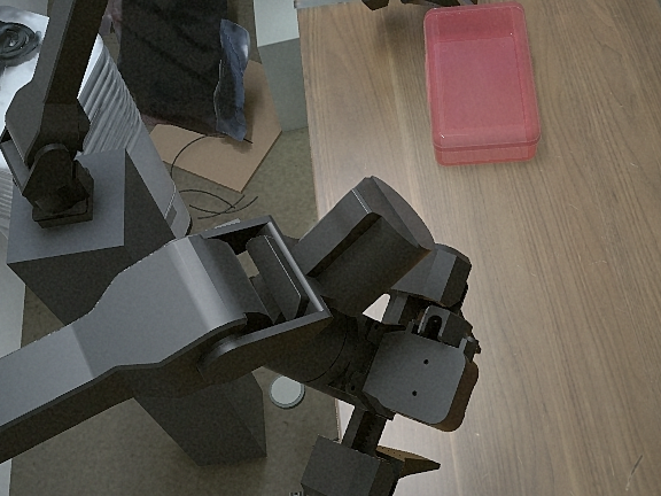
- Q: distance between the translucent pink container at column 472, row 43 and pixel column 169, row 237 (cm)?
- About 50.4 cm
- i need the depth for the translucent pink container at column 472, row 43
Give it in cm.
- About 103.0 cm
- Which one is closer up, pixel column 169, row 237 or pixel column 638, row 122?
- Pixel column 638, row 122
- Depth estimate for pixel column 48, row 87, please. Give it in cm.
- About 89.6 cm
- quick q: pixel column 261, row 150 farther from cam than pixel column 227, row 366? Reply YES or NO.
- YES
